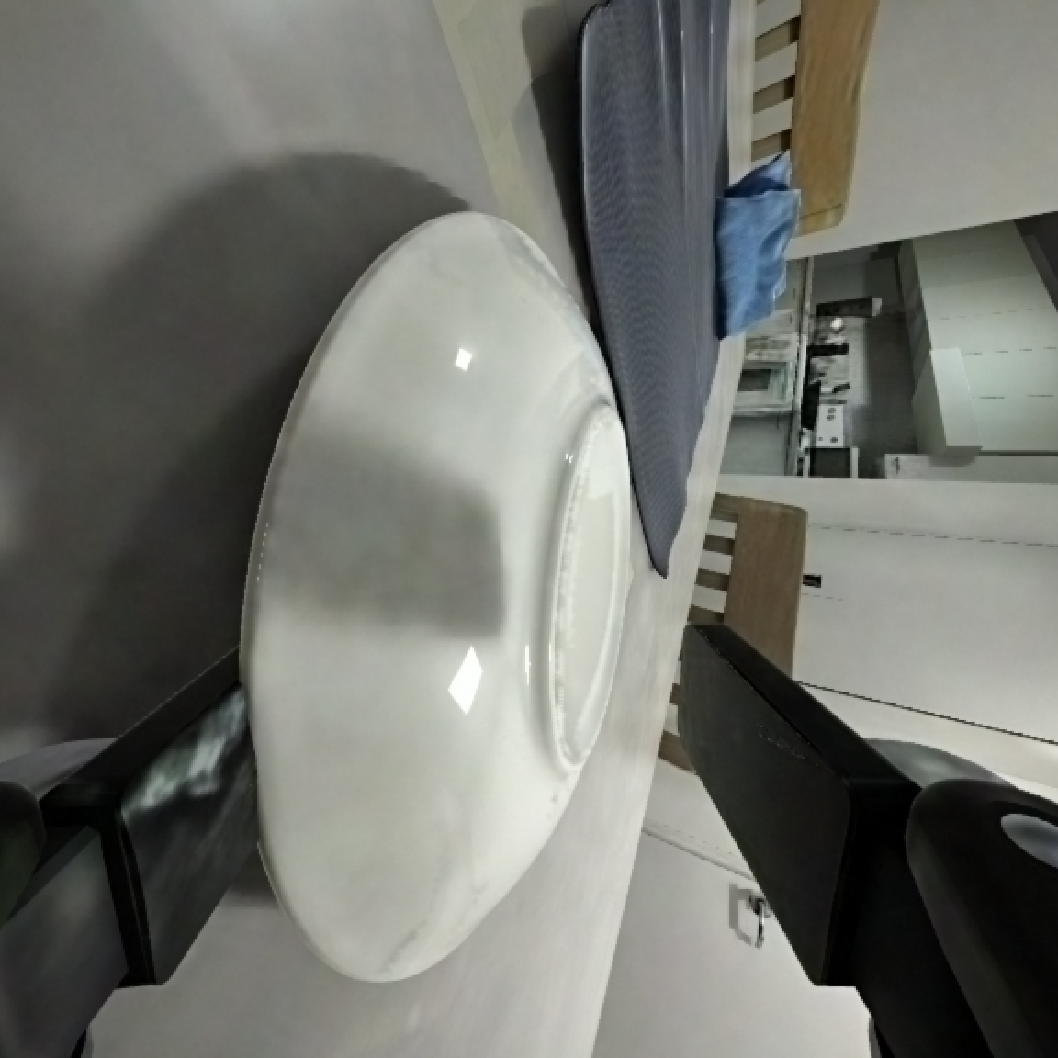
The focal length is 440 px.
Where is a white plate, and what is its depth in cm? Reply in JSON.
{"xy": [467, 585], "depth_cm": 7.1}
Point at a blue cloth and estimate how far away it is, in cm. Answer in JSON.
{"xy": [742, 276], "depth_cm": 45.0}
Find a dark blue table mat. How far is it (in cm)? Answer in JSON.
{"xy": [641, 149], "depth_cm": 23.2}
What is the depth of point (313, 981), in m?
0.10
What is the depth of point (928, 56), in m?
1.02
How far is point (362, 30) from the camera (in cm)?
9.0
